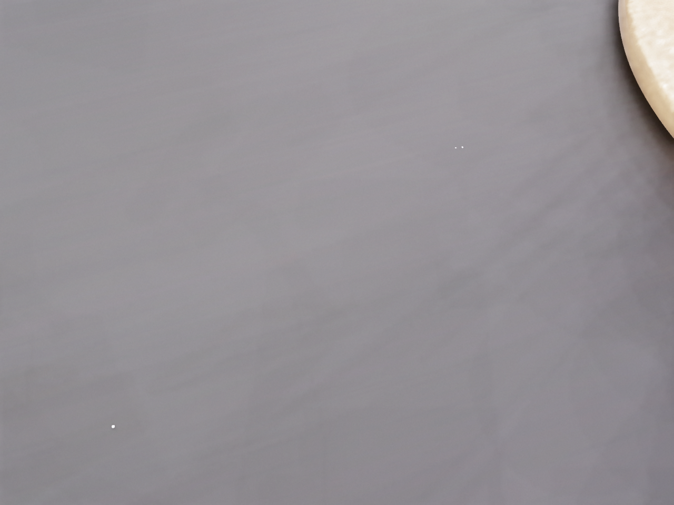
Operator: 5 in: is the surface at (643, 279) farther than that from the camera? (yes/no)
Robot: Yes.
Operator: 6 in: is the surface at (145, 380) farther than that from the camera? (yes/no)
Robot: Yes.
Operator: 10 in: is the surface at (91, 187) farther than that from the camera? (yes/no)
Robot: No.
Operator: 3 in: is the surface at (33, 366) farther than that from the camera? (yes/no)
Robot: Yes.
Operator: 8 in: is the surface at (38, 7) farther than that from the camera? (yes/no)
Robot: Yes.
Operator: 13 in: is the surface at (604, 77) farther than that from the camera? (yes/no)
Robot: No.
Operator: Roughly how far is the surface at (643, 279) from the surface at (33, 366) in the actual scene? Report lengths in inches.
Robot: 5.8 in.
